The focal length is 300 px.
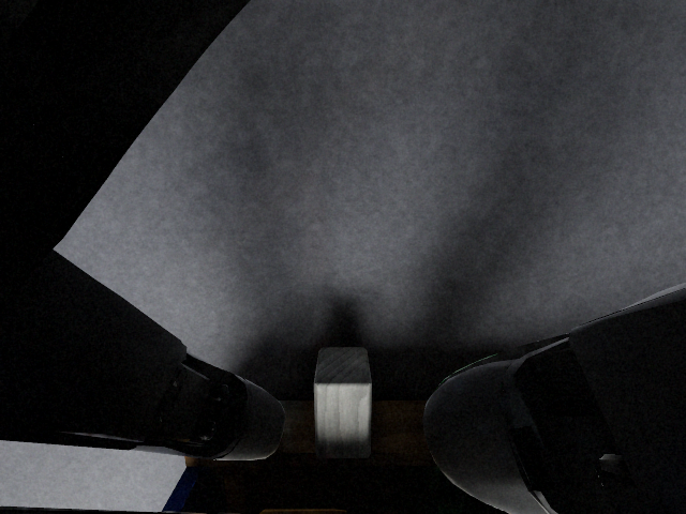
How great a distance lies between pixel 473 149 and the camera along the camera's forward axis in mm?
95

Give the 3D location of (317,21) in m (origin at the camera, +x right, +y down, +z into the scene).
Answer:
(-0.007, -0.068, 0.087)

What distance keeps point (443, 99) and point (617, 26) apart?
5.3 centimetres

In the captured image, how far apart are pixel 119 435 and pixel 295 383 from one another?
8.1cm

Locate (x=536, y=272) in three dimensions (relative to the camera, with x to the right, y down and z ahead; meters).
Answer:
(0.066, 0.005, 0.104)

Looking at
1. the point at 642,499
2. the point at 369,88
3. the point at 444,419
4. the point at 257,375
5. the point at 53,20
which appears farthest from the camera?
the point at 257,375

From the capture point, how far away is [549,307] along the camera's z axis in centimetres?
10.6

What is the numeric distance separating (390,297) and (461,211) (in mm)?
37

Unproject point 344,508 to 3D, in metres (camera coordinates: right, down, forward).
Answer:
(0.001, 0.096, 0.115)

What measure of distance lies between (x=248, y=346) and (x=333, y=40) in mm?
104

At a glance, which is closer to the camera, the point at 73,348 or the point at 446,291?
the point at 73,348

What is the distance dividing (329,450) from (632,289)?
0.377 ft

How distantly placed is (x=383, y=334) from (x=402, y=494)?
6.2 centimetres

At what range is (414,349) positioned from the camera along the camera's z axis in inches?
4.34

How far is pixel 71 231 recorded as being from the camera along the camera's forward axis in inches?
3.98

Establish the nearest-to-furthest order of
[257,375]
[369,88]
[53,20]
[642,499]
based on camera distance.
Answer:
[53,20], [642,499], [369,88], [257,375]

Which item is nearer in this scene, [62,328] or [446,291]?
[62,328]

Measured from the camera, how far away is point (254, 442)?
0.067 m

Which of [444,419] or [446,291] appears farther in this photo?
[446,291]

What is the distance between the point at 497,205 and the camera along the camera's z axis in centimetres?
9.9

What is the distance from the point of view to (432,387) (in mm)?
114

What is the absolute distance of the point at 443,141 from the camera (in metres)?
0.094

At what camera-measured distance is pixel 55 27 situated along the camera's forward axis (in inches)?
0.74
